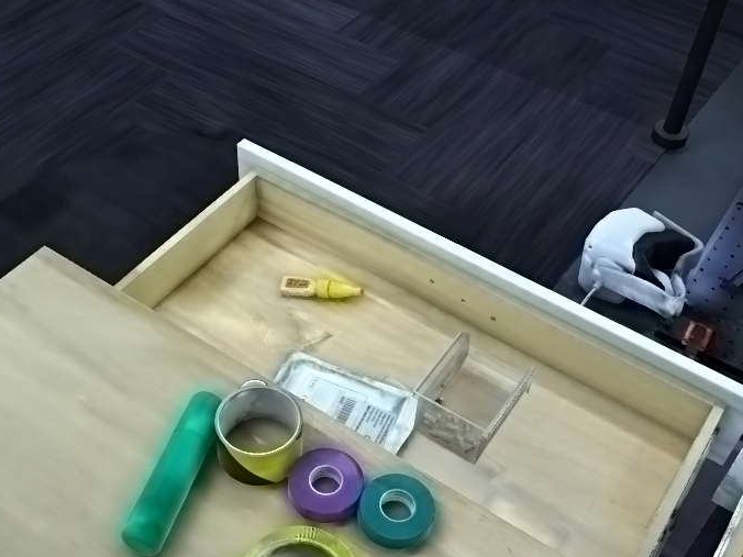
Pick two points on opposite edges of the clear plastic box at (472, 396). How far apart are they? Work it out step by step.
Actual span: about 10.9 cm
Edge pixels: (432, 366), (504, 420)
Apparent span = sqrt((504 - 432)^2 + (420 - 366)^2) = 90 px
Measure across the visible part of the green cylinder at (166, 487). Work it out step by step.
Actual span: about 17.4 cm
Edge pixels: (135, 551), (214, 393)
Apparent span = sqrt((214 - 135)^2 + (551 - 393)^2) = 177 px
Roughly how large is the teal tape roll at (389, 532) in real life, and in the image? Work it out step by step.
Actual span: about 7.4 cm
Edge pixels: (387, 548), (405, 474)
Apparent span = sqrt((405 - 387)^2 + (548 - 474)^2) = 76 px
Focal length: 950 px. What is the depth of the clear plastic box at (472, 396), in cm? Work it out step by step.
Distance = focal length * actual span / apparent span = 950 * 10.9 / 90 = 115.1 cm
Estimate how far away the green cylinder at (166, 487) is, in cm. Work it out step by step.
Distance = focal length * actual span / apparent span = 950 * 17.4 / 177 = 93.4 cm
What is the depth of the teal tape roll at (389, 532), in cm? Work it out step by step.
Distance = focal length * actual span / apparent span = 950 * 7.4 / 76 = 92.5 cm
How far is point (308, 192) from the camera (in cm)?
133.7
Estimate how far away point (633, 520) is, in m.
1.098
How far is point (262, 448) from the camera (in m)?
0.968
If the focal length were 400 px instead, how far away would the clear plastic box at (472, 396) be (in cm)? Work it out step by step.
Distance = focal length * actual span / apparent span = 400 * 10.9 / 90 = 48.4 cm
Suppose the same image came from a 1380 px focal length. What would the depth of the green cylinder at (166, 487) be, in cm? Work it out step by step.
Distance = focal length * actual span / apparent span = 1380 * 17.4 / 177 = 135.7 cm
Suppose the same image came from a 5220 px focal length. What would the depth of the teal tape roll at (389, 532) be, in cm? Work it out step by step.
Distance = focal length * actual span / apparent span = 5220 * 7.4 / 76 = 508.3 cm
